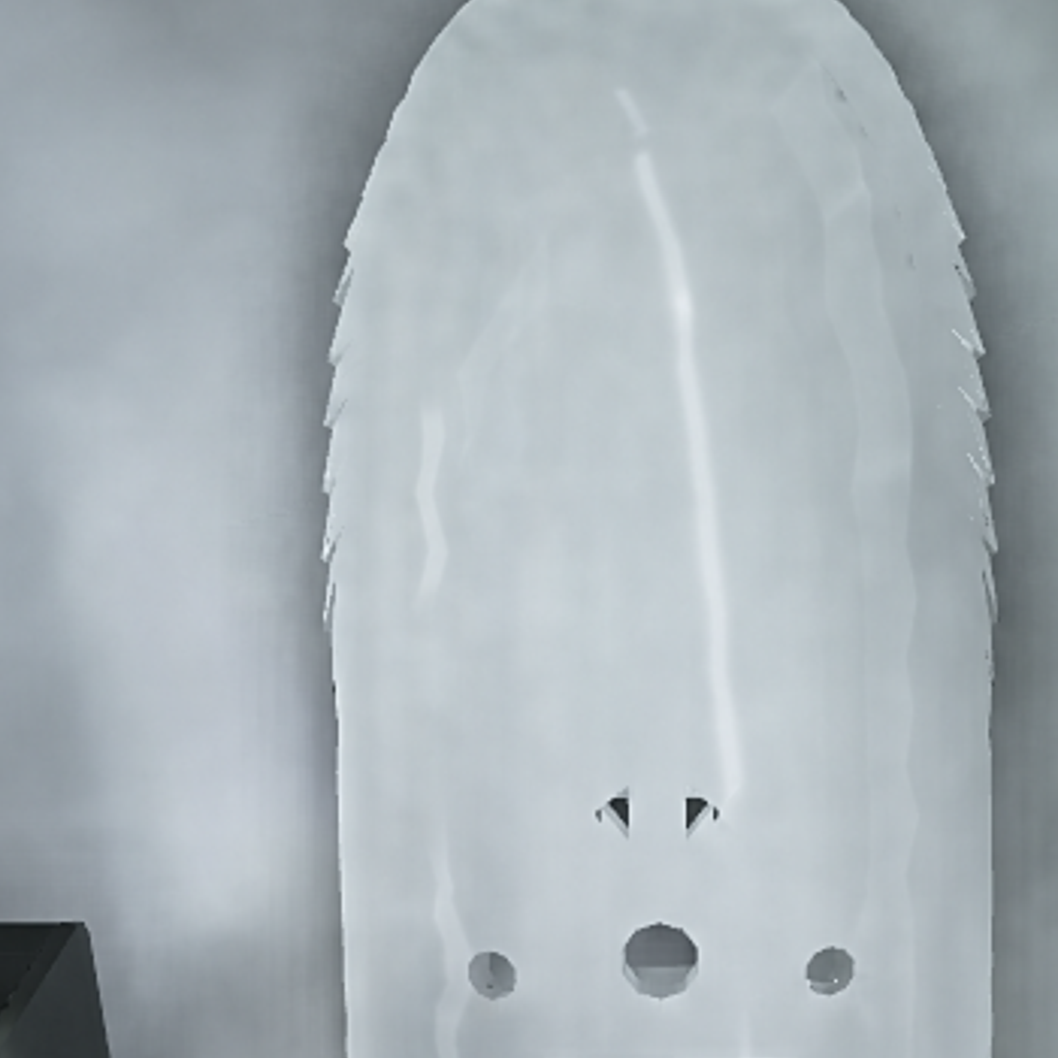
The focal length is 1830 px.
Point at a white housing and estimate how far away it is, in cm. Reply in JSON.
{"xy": [566, 361], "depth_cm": 8.6}
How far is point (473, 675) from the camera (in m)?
0.089
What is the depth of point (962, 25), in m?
0.097
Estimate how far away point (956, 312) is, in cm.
9.4
